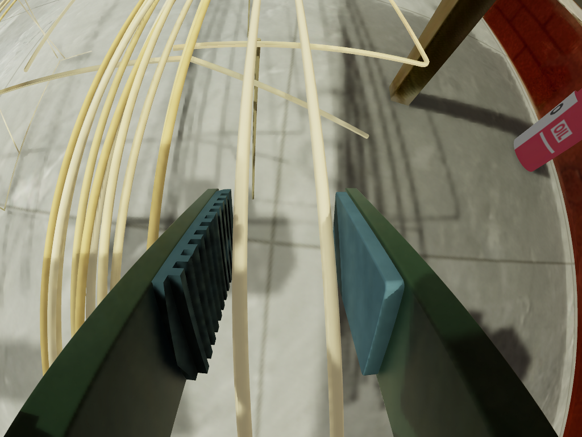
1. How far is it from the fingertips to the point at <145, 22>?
Something like 113 millimetres.
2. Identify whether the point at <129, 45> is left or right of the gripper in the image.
Pretty sure it's left.
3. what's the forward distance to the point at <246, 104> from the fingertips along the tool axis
Around 12 millimetres forward.
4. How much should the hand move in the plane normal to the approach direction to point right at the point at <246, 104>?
Move the gripper 11 millimetres left and 36 millimetres up.
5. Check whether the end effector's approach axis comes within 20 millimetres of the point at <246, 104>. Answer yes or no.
No.
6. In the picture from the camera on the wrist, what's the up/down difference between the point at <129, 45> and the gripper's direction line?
You need 68 millimetres up.
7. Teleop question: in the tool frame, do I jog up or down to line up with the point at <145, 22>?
It's up in the gripper's frame.
